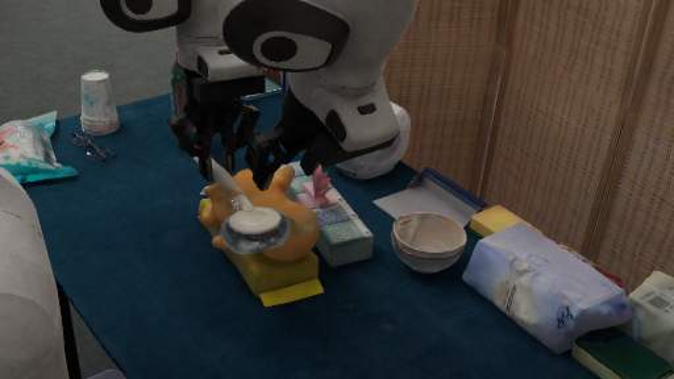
Is the beige bowl located at x=448, y=240 nearer the camera than the spot at pixel x=298, y=130, or is it the reverse? Return JSON.
Answer: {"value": "spot at pixel x=298, y=130"}
Estimate depth: the lavender tissue pack located at x=515, y=278. Measure in m. Round it. Return JSON.
Answer: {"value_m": 1.2}
the camera and the spot at pixel x=292, y=279 more than 0.68 m apart? Return JSON.
Answer: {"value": true}
How far back from the lens is the spot at pixel x=99, y=316? Measure in m. Round it. Return JSON.
Answer: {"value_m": 1.1}
Could you estimate how far the spot at pixel x=366, y=284 is from the camera? Measure in m. Round it. Return JSON.
Answer: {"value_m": 1.2}
What is the direct line distance between the lavender tissue pack located at x=515, y=278 and the spot at pixel x=378, y=263? Measure in m. Round it. Return JSON.
Answer: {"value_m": 0.2}
The spot at pixel x=378, y=263 is how far from the camera? Measure in m. Round it. Return JSON.
Answer: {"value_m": 1.3}
Could you estimate how far the spot at pixel x=375, y=269 is from the camera? Measure in m. Round it. Return JSON.
Answer: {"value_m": 1.3}
